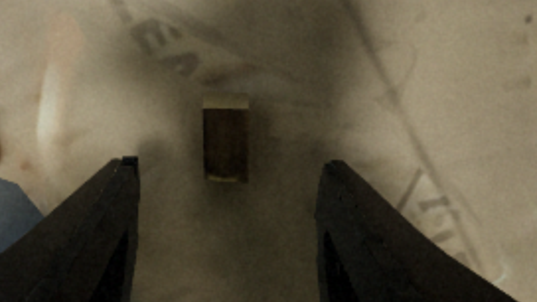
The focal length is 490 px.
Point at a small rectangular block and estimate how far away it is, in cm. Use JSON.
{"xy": [231, 149], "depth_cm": 11.5}
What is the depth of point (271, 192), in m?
0.132
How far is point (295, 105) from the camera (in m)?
0.123
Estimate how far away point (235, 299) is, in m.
0.144
